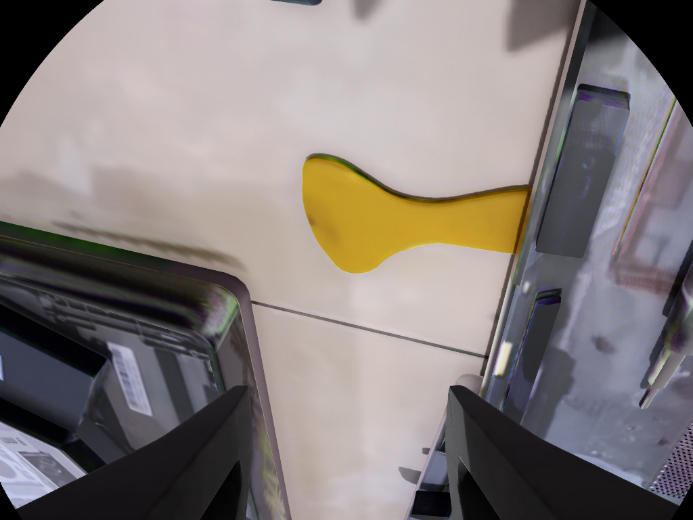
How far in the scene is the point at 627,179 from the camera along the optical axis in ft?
0.62

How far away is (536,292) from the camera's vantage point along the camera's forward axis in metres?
0.23

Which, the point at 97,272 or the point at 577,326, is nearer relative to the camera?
the point at 577,326

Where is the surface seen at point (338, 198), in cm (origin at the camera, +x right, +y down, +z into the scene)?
(-0.3, -2.1, 23.4)

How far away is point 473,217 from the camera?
223mm

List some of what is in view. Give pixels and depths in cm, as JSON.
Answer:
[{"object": "small black drive", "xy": [58, 370], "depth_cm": 30.4}]

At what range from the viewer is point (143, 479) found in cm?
8.1

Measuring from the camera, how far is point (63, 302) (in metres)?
0.29

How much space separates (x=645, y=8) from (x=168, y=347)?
0.932ft

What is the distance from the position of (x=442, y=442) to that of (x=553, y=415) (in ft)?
0.18

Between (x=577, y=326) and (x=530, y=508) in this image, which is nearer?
(x=530, y=508)

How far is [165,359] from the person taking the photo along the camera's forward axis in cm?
29.3

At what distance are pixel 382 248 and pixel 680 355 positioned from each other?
0.10 metres

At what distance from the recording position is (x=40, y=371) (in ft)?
1.02

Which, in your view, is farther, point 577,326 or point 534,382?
point 534,382

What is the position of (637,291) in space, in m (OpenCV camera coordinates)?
(0.090, 0.010, 0.215)

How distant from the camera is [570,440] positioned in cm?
27.3

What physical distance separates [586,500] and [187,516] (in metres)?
0.05
